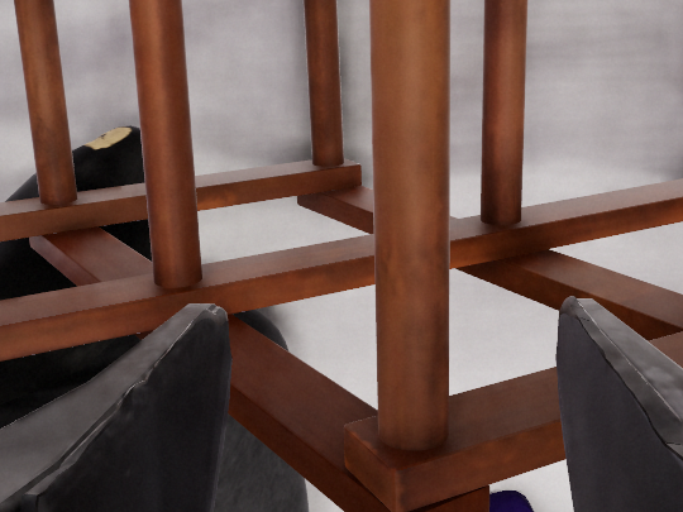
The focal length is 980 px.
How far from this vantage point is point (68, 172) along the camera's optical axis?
337 millimetres

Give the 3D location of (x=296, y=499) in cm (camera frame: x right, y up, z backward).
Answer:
(-1.8, -10.1, -40.3)

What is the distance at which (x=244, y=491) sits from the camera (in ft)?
1.205

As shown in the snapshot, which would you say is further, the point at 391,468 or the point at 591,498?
the point at 391,468

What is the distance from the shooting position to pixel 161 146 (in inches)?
9.50

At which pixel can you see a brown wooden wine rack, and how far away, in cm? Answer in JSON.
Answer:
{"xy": [428, 483], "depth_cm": 16.7}

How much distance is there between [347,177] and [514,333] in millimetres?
96

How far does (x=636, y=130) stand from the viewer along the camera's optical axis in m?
0.366

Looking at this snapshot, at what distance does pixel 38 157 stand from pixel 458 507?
21.8 cm

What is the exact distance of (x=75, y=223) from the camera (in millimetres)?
338

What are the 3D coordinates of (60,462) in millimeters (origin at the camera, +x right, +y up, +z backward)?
(-25, -19, -89)

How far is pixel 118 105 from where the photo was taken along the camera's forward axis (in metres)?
0.419

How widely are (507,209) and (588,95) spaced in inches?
3.72

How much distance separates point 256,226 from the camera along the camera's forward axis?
1.377 feet

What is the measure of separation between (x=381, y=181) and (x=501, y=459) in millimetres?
55

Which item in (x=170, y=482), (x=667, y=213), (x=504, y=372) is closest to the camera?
(x=170, y=482)

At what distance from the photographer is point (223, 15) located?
394 millimetres

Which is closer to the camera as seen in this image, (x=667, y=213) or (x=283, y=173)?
(x=667, y=213)
